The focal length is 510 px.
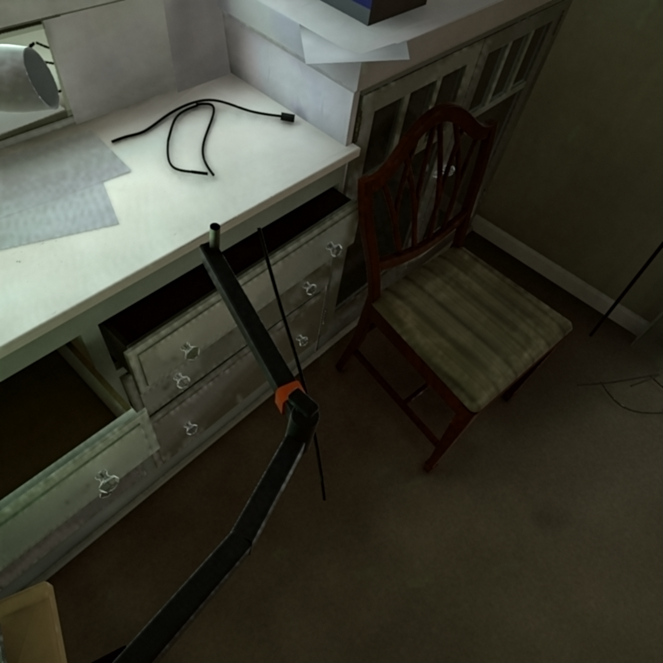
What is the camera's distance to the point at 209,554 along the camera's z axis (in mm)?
1409

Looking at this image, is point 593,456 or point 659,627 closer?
point 659,627

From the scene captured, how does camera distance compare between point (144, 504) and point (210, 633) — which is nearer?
point (210, 633)

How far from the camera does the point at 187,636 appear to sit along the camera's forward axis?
1289 mm

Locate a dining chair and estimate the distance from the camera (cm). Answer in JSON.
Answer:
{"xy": [430, 321], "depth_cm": 140.5}

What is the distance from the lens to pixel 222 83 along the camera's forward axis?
4.127 ft

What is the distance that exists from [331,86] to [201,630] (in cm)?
135.4

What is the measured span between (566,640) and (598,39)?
182.2 centimetres

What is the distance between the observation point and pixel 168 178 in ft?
3.341

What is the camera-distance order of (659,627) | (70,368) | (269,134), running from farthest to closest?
(659,627) > (269,134) > (70,368)

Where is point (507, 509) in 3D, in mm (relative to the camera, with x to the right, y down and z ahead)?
(552, 559, 1591)

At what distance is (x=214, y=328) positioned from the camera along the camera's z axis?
41.36 inches

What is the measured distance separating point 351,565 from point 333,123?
3.849 ft

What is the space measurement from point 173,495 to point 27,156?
97.4cm

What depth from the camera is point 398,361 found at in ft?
6.159

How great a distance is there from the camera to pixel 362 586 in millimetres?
1408

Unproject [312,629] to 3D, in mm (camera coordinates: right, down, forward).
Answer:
(-51, 783, 1332)

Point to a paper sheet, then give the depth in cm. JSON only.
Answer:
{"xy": [88, 159], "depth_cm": 102.1}

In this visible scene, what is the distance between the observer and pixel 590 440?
177.6cm
